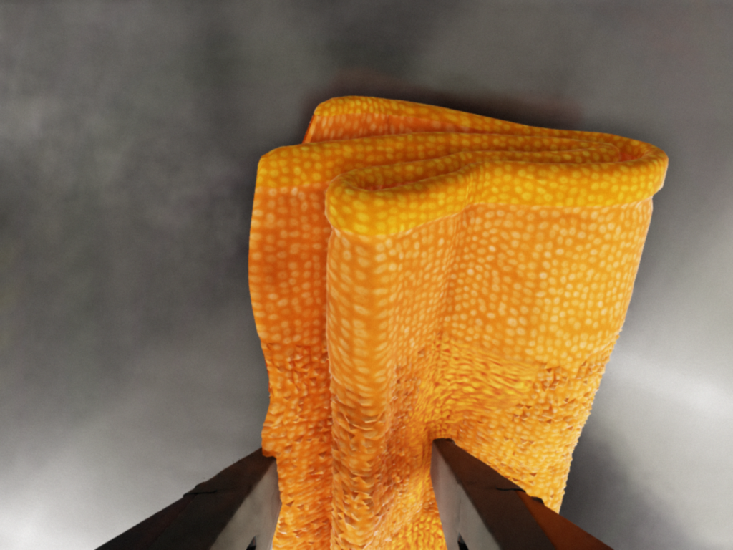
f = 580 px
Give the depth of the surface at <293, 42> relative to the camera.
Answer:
About 12.7 cm
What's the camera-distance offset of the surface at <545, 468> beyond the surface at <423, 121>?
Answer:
About 2.3 cm
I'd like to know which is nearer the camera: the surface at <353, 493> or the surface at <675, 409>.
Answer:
The surface at <353, 493>
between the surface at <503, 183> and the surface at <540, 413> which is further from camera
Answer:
The surface at <540, 413>
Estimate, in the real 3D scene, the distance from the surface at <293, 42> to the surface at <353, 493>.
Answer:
About 9.7 cm
